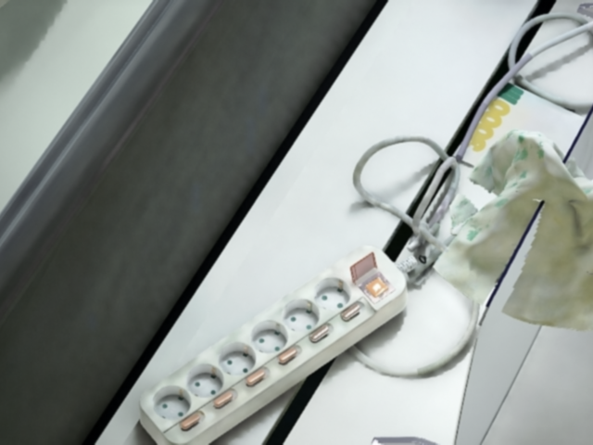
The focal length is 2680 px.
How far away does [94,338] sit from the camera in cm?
266.8

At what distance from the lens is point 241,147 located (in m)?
2.857

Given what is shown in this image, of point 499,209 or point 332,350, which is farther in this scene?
point 332,350

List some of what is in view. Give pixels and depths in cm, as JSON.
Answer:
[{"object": "light grey cable", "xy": [537, 20], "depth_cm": 306.0}, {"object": "white power strip", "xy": [216, 403], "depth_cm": 274.0}]

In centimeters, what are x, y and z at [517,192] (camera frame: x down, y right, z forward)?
(-2.8, 20.2, 245.0)

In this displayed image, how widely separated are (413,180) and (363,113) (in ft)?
0.345

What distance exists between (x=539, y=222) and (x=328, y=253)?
470 millimetres

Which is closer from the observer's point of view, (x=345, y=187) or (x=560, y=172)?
(x=560, y=172)

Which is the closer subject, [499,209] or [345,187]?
[499,209]

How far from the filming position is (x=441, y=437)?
109.05 inches

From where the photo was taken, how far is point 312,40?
9.623 feet

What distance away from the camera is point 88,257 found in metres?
2.544

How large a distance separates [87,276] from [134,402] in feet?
0.869

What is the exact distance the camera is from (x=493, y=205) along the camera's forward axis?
2467 mm

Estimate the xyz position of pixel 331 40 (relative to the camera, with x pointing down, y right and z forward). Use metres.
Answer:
(-0.204, 0.039, 3.002)

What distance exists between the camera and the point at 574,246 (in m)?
2.467

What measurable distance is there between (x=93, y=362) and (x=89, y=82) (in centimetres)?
43.9

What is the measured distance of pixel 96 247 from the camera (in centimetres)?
255.5
